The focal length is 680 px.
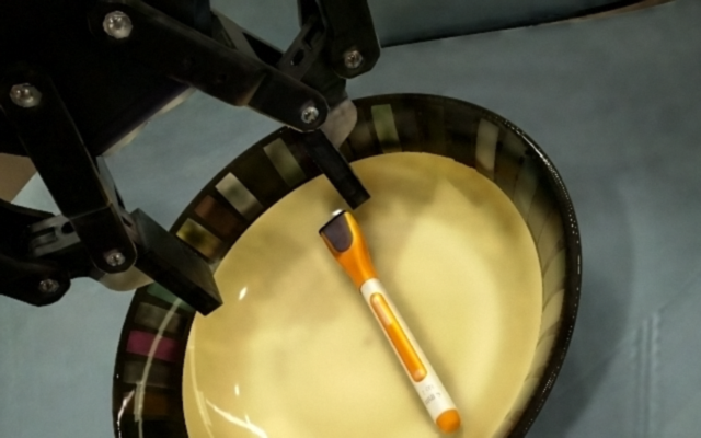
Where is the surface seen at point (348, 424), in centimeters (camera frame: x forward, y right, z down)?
(27.7, -0.1, 8.4)

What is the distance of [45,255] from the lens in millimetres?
188

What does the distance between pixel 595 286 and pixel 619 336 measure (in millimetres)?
24

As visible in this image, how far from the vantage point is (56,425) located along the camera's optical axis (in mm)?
359

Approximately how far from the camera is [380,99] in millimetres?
306

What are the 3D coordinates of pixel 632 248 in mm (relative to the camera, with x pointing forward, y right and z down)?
(261, 109, 11)

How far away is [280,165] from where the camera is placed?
1.089 feet

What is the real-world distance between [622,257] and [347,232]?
12.1 centimetres

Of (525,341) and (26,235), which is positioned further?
(525,341)

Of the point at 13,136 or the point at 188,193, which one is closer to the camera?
the point at 13,136

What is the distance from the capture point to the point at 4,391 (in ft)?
1.246

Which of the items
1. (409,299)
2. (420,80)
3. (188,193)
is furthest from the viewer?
(188,193)

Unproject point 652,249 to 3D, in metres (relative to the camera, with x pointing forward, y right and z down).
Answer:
(0.255, 0.114, 0.011)

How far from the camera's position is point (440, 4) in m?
0.392

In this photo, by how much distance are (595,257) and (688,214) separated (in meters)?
0.038

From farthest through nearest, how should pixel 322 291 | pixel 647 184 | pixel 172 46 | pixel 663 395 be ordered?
pixel 322 291
pixel 647 184
pixel 663 395
pixel 172 46

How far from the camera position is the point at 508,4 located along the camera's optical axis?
37.8 centimetres

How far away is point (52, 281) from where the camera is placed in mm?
187

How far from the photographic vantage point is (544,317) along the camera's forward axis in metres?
0.227

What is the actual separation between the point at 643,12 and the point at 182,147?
288 mm

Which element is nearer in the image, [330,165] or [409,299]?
[330,165]

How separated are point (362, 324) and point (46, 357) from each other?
20.1cm

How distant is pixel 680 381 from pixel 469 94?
0.629ft
